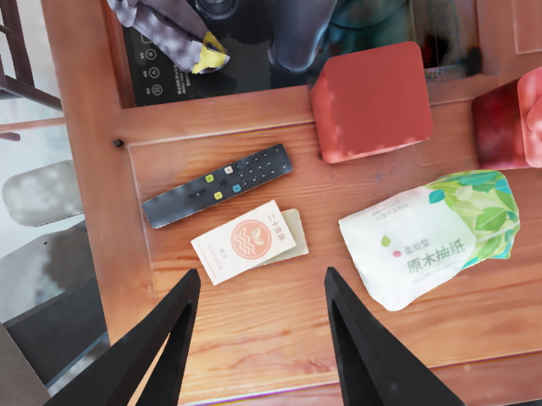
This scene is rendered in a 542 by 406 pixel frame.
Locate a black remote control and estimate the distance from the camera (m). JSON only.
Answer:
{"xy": [236, 174], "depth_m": 0.251}

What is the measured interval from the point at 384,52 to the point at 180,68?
224 millimetres

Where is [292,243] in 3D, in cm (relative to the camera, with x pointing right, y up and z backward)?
(2.3, -4.3, -23.5)

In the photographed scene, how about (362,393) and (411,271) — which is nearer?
(362,393)

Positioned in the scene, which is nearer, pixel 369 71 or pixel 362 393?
pixel 362 393

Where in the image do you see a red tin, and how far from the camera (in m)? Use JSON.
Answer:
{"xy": [366, 90], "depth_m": 0.203}

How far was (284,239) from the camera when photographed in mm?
235

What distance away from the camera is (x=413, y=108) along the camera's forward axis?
0.673ft

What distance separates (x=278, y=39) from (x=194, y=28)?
0.09 m

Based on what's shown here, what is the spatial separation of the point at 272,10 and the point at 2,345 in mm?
576

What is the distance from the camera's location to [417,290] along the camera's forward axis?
211mm

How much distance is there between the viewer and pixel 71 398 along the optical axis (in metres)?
0.06

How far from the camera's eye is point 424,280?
0.677ft

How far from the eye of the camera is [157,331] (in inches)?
3.07

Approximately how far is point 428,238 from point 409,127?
0.345 feet

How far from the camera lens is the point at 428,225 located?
8.02 inches

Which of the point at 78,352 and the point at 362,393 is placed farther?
the point at 78,352

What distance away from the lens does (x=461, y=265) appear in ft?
0.69

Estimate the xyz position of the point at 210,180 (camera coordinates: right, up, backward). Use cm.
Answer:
(-7.0, 2.6, -25.0)
